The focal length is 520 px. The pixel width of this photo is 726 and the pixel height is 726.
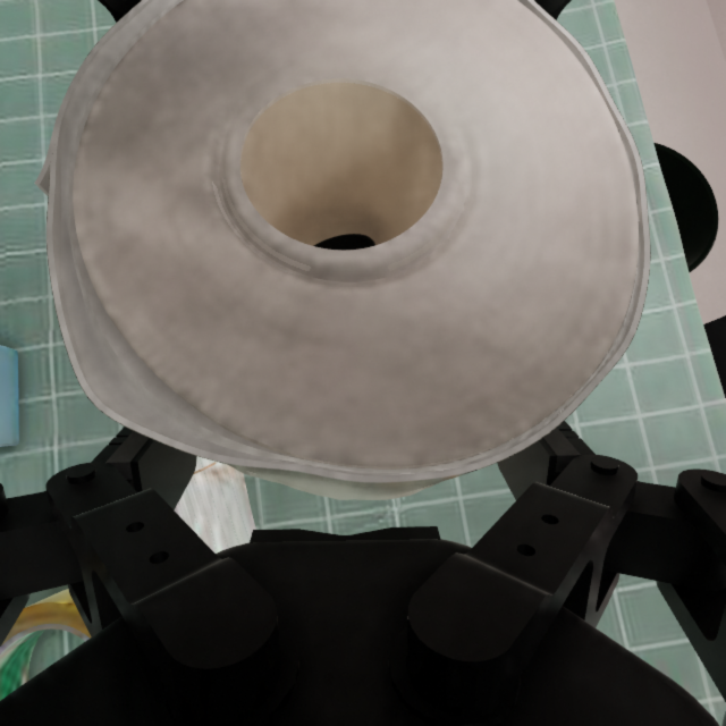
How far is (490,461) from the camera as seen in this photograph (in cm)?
9.0

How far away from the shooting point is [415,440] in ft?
0.295

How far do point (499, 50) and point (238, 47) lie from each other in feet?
0.187

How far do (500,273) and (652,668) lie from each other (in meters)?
0.066

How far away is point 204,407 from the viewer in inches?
3.56

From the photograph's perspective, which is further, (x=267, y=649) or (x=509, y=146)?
(x=509, y=146)

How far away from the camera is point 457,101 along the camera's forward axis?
0.111 meters

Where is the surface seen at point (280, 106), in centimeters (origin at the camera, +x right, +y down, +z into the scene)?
(-1.8, -5.5, 11.3)

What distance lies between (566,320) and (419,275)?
0.029 metres

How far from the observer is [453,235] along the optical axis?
0.339ft

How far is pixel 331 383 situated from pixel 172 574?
39mm

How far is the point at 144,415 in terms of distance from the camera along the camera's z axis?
94mm

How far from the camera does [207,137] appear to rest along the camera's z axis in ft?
0.349

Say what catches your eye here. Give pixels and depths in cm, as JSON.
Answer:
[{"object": "white toilet paper roll", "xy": [489, 92], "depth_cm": 11.2}]

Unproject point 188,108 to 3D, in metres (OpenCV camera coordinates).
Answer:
(-0.036, -0.053, 0.108)

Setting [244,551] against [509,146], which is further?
[509,146]

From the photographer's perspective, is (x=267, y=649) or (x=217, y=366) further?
(x=217, y=366)

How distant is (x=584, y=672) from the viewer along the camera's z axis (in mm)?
61
